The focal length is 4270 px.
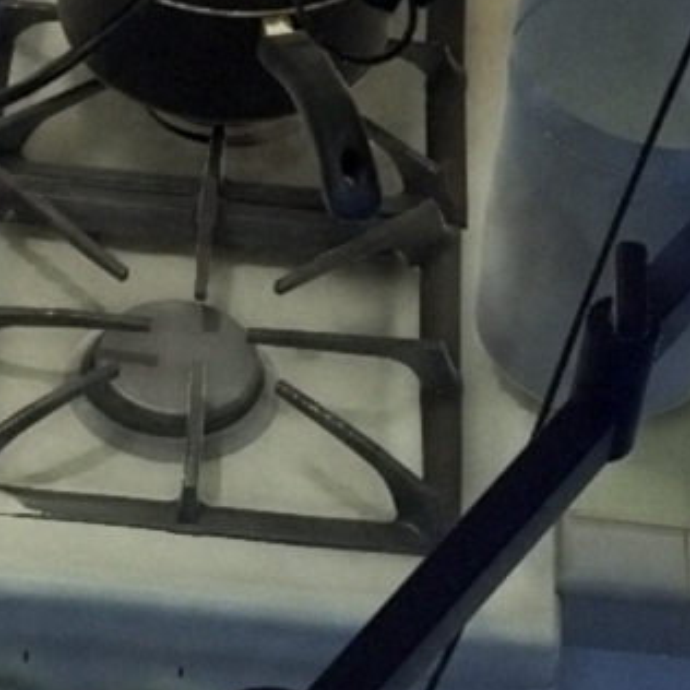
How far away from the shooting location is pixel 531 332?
2076 millimetres

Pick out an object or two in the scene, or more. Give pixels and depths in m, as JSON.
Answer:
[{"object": "burner grate", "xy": [415, 536], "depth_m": 2.046}]

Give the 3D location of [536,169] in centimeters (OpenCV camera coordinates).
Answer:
(9.0, -8.2, 200.3)

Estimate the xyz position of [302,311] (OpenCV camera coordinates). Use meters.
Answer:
(-0.022, -0.017, 2.177)

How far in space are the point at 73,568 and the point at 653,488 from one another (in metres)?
0.29

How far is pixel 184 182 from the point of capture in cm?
220.7

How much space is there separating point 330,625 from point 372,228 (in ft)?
0.88

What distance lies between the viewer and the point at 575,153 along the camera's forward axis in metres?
1.97

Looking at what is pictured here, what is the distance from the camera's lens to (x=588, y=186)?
198.5 centimetres

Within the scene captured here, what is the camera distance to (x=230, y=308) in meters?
2.17

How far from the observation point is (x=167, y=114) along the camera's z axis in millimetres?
2268

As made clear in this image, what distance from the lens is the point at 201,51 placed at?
2.15m

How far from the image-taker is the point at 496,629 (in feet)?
6.60

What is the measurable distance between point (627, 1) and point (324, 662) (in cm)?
35.4

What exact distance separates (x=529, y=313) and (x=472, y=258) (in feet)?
0.43
